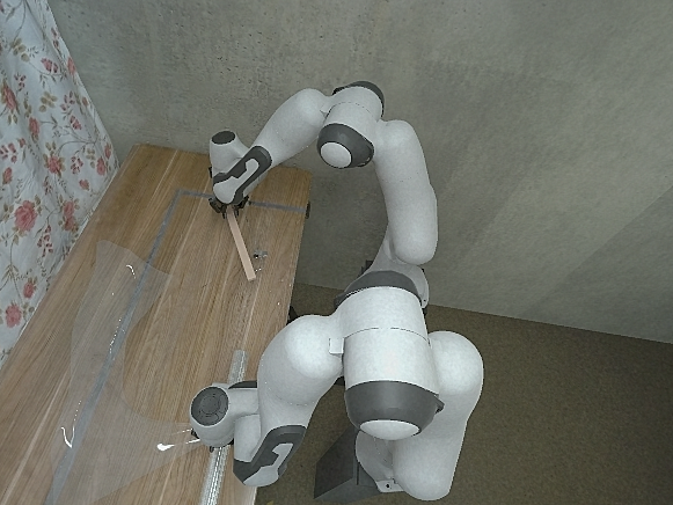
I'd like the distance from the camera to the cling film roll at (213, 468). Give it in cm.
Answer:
91 cm
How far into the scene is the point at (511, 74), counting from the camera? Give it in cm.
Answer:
126 cm
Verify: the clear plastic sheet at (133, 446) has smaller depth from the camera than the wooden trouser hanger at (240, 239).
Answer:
Yes
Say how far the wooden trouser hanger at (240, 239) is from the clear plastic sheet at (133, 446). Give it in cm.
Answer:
66 cm
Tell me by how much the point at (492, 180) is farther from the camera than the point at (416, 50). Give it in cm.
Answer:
38 cm
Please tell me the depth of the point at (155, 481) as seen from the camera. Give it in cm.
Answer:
91 cm
